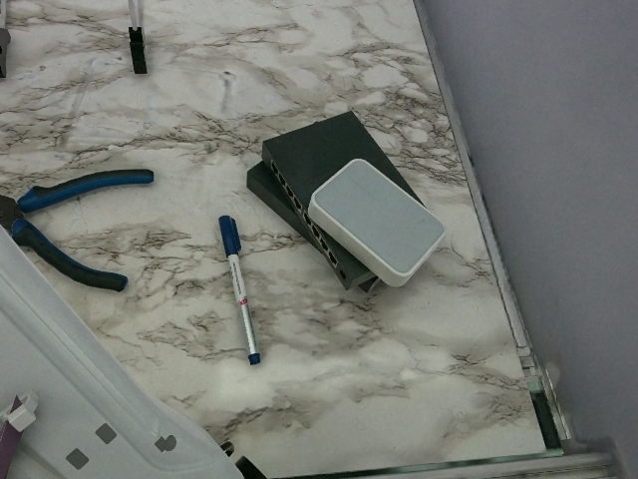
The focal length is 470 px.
Let me know the depth of the small network switch at 401,247. [centimeters] Number only.
Answer: 37.8
Could you tell me how far apart the small network switch at 401,247 and the dark grey network switch at 256,176 really are? [centimeters] Number only.
Answer: 16.0
Judge whether the pliers at 51,252 lies more than 20 centimeters away from the camera.
Answer: Yes.
What's the depth of the dark grey network switch at 256,176 in this frame? [centimeters] Number only.
Answer: 45.0
What distance is the stand at 138,55 from the camera at? [centimeters] Number only.
Answer: 51.3
